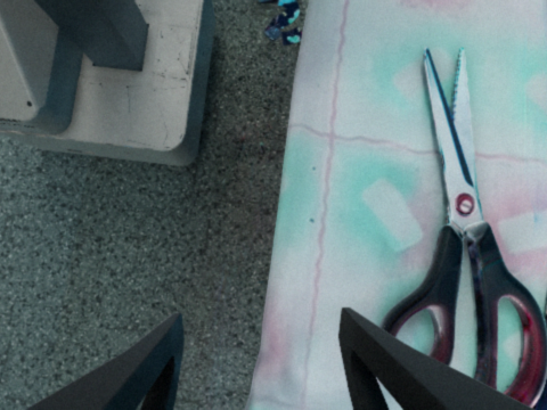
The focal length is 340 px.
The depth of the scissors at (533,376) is 18 cm.
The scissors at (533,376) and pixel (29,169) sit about 123 cm from each other.
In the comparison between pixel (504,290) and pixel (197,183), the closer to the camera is pixel (504,290).
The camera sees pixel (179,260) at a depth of 101 cm.
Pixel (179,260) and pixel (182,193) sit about 21 cm from each other.
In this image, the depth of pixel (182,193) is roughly 102 cm.
